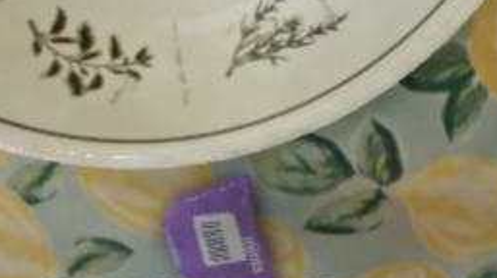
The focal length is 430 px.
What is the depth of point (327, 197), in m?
0.245
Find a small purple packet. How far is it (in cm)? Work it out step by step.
Location: (219, 230)
Edges: (172, 253), (257, 231)
Span in the image = √((257 − 172)² + (253 − 231)²) = 88 px
Real span ≈ 4.9 cm
Distance = focal length × real span / span in the image = 430 × 4.9 / 88 = 23.9 cm
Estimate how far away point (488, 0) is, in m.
0.228
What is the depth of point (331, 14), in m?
0.192
